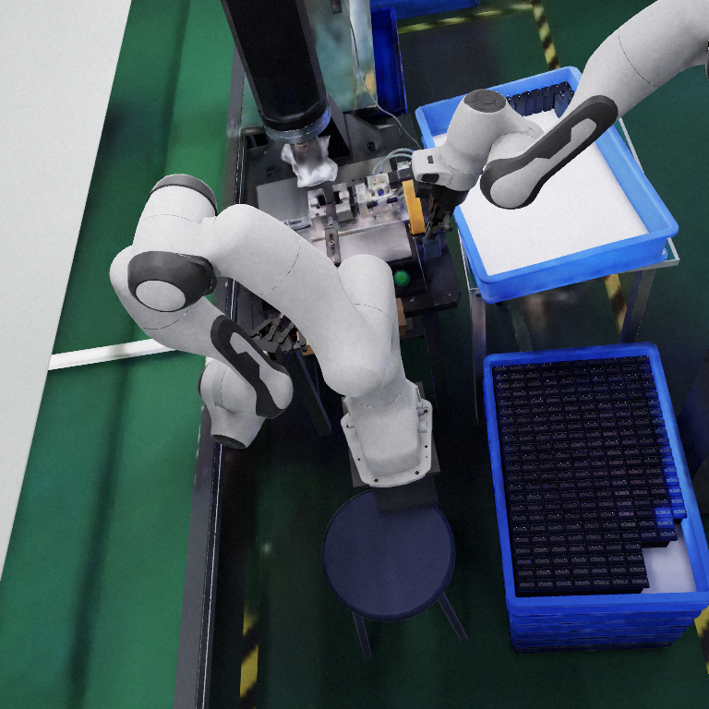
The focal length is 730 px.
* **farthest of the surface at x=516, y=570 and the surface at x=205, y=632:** the surface at x=516, y=570
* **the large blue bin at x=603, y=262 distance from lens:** 1.53 m
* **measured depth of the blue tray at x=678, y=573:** 1.55 m
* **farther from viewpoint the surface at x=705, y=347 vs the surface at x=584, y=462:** the surface at x=705, y=347
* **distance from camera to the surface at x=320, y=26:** 2.27 m
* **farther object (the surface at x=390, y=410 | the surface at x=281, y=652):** the surface at x=281, y=652
